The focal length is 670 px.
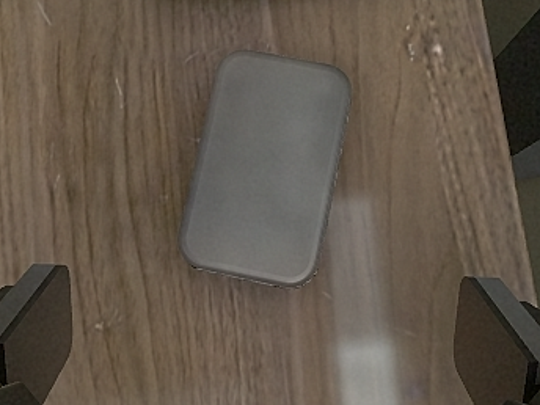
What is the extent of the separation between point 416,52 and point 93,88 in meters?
0.150

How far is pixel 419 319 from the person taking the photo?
0.288 m

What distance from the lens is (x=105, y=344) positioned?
0.943 ft

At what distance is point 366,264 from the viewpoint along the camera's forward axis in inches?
11.47

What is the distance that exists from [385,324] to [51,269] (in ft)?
0.594

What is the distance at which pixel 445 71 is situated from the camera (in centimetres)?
30.3

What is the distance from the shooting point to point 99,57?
307 mm

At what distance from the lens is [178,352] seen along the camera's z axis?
0.287 meters

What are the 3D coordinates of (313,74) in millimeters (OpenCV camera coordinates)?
(18, -54, 279)

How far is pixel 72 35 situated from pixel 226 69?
8.3 cm

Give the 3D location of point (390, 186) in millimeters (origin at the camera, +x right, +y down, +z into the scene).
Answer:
(53, -7, 296)

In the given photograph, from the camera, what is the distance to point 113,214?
296 mm

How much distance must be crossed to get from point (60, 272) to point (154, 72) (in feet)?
0.602

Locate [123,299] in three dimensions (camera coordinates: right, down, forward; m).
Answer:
(-0.064, 0.042, 0.290)

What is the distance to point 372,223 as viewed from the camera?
29.4 cm

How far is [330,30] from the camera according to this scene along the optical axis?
0.307 metres

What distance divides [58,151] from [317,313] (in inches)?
5.41
